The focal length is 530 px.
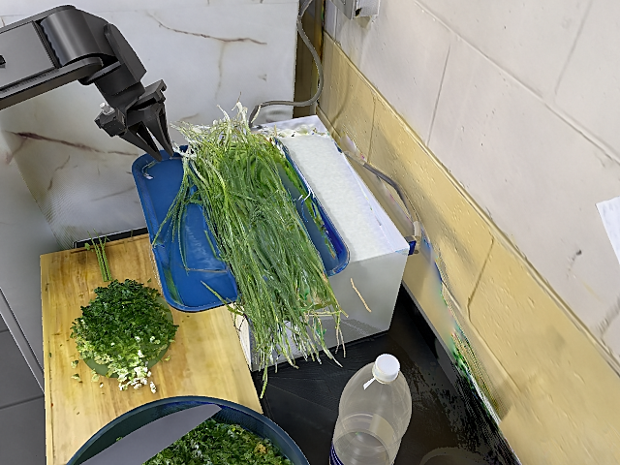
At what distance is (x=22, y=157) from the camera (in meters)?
1.09

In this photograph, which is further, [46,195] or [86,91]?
[46,195]

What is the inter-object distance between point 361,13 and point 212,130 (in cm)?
34.9

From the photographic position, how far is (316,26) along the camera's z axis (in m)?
1.24

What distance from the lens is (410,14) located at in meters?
0.85

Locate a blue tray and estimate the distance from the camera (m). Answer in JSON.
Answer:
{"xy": [192, 295], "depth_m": 0.776}

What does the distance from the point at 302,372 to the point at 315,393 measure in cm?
4.9

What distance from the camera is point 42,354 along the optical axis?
4.949ft

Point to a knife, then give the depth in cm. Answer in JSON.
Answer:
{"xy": [133, 447], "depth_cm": 62.4}

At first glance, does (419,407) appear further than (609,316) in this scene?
Yes

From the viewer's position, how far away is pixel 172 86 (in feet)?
3.59

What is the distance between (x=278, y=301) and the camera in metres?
0.73

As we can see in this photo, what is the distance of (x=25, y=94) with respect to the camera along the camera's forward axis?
2.168 ft

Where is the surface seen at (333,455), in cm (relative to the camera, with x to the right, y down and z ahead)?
(3.6, 33.4, 78.8)

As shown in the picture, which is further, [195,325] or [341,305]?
[195,325]

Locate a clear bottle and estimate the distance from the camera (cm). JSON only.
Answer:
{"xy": [387, 406], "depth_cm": 64.6}

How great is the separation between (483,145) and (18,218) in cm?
100.4

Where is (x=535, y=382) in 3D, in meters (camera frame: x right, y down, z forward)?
(0.327, 0.217, 0.765)

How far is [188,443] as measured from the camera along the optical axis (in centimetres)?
74.4

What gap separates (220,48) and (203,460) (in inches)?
30.53
